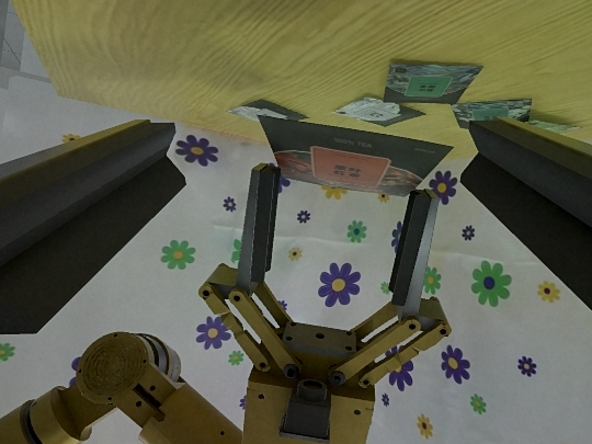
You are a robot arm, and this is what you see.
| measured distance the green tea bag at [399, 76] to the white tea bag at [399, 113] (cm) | 10.4 |
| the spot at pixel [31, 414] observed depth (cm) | 42.7 |
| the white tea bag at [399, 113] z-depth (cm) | 41.0 |
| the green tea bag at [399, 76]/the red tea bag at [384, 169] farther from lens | green tea bag |
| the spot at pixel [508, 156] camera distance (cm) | 8.2 |
